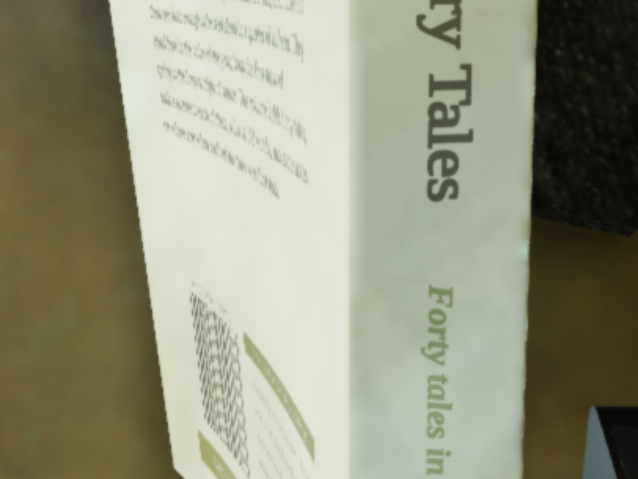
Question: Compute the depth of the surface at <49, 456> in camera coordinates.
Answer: 0.283 m

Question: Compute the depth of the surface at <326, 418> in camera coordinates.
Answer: 0.143 m

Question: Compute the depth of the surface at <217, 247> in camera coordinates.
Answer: 0.202 m

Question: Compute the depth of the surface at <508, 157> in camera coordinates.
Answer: 0.124 m

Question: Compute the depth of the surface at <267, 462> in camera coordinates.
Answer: 0.189 m

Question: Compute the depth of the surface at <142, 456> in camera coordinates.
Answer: 0.276 m

